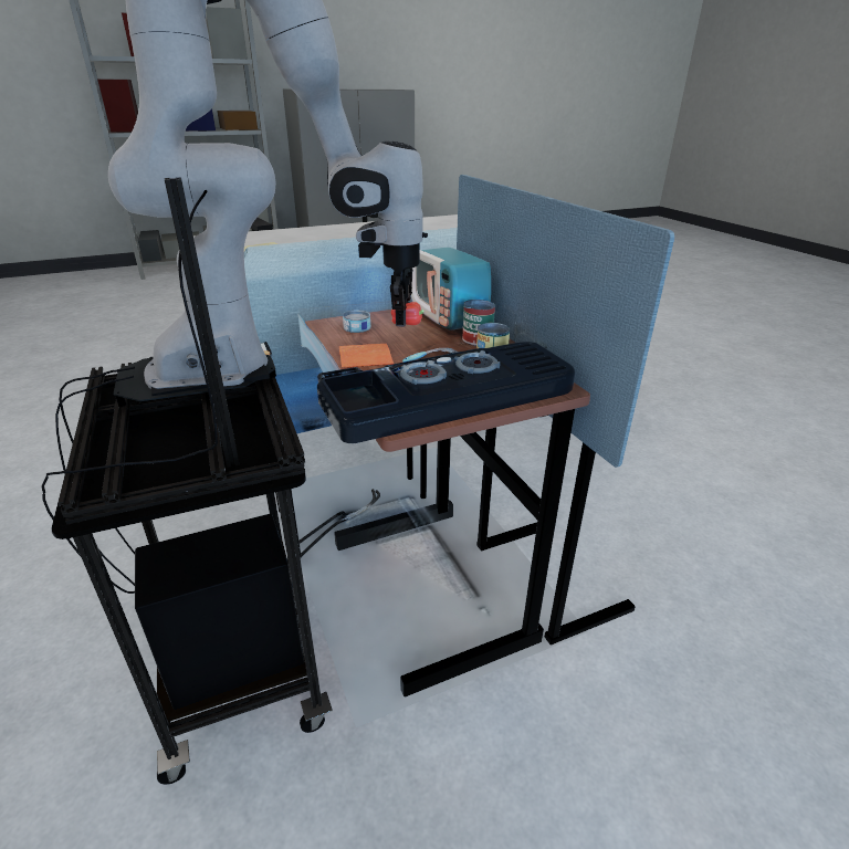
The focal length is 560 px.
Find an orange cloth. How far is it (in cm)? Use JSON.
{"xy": [380, 357], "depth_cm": 117.7}
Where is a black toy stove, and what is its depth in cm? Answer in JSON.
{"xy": [416, 406], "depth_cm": 92.1}
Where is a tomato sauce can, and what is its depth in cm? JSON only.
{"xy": [472, 313], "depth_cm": 120.5}
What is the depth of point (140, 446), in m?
0.96
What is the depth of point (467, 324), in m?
1.23
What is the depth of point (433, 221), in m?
2.45
